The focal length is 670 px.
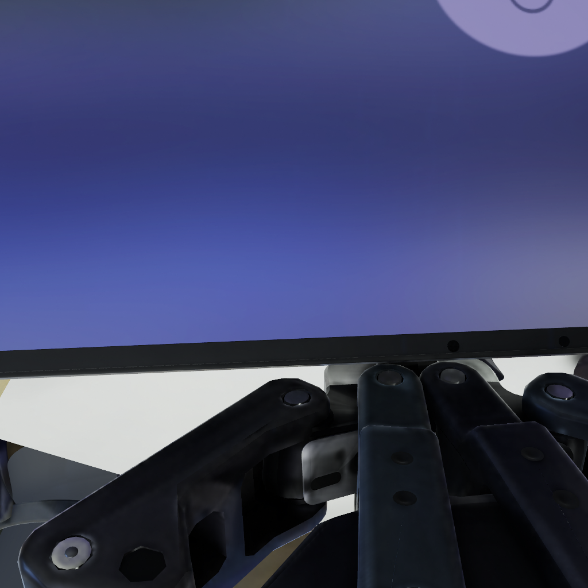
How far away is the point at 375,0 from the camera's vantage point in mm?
139

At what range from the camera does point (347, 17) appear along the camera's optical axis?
138 millimetres

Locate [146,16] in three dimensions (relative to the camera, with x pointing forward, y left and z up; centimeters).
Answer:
(13.7, 3.0, 5.7)

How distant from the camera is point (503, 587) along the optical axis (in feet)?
0.275

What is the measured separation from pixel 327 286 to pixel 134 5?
2.76 inches

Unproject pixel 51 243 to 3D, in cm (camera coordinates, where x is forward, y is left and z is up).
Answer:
(13.0, 4.7, 1.0)

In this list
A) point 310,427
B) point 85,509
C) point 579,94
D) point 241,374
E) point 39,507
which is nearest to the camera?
point 85,509

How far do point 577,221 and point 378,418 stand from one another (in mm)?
60

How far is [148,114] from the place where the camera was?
0.134 meters

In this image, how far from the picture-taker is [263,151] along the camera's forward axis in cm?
13.4

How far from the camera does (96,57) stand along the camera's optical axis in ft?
0.443

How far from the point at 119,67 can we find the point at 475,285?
0.275ft

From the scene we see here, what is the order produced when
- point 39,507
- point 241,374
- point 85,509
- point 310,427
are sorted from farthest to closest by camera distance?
point 39,507 → point 241,374 → point 310,427 → point 85,509

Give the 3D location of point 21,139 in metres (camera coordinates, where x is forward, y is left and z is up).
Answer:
(0.133, 0.054, 0.031)

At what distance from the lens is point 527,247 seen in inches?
5.25

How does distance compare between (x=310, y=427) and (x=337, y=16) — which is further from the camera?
(x=337, y=16)

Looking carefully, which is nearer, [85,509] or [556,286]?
[85,509]

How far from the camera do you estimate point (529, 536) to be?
0.087 m

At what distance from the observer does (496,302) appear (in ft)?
0.433

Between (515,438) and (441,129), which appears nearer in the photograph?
(515,438)

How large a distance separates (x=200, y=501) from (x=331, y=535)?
0.80 inches

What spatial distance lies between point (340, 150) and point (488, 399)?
56 millimetres
